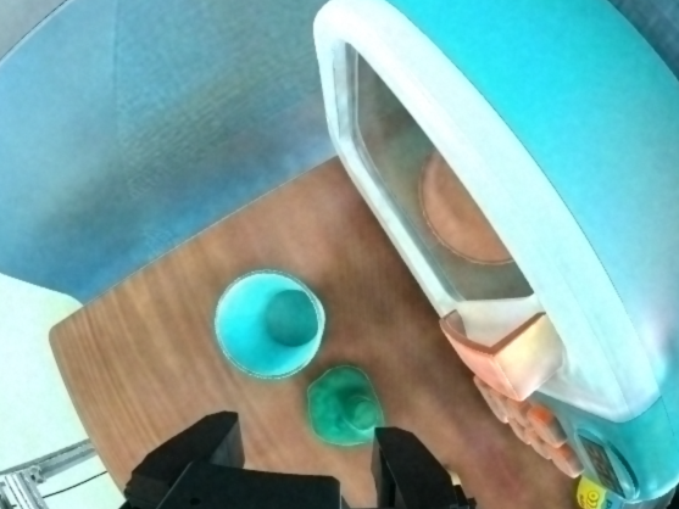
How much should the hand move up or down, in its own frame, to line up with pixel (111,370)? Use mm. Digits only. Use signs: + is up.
-26
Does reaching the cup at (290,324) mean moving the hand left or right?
left
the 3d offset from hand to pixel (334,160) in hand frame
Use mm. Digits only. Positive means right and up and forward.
(+5, +134, +121)
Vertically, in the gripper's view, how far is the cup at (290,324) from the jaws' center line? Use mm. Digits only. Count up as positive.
+25
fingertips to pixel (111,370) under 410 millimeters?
Yep.
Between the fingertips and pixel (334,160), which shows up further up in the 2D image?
Pixel (334,160).
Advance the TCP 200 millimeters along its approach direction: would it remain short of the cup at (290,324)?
Nope.
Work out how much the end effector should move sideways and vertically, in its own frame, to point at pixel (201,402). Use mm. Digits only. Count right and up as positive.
(-85, -35)
